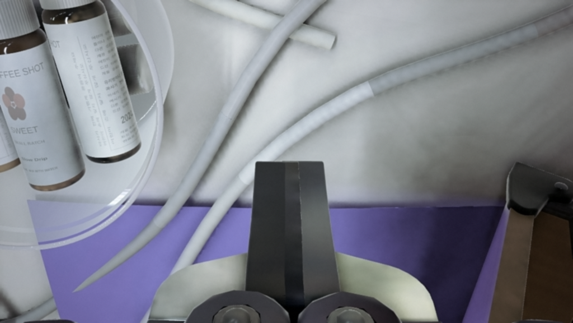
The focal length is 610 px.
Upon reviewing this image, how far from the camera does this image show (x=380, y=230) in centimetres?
30.4

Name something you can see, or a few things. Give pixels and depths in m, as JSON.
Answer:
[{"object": "small bottle", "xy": [85, 67], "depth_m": 0.223}, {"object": "grey cable", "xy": [192, 179], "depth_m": 0.277}]

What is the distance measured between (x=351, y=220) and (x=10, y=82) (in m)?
0.164

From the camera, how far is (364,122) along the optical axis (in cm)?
28.3

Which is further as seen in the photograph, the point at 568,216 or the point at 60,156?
the point at 568,216

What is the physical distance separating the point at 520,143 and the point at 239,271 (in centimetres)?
23.5

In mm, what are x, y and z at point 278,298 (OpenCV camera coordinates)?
(-1, 16, 73)

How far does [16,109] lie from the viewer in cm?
23.1

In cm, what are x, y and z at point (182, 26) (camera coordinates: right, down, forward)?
(-4.5, -5.9, 26.4)

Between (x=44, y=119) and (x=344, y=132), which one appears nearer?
(x=44, y=119)

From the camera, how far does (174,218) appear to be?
0.299 metres

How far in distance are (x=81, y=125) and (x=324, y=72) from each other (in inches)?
4.18

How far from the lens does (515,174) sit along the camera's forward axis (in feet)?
0.910

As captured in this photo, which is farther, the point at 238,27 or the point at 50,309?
the point at 50,309

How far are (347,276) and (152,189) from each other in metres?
0.234

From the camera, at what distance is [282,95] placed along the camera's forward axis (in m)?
0.277

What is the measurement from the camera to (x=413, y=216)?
300mm

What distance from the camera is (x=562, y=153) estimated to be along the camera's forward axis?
28.7cm
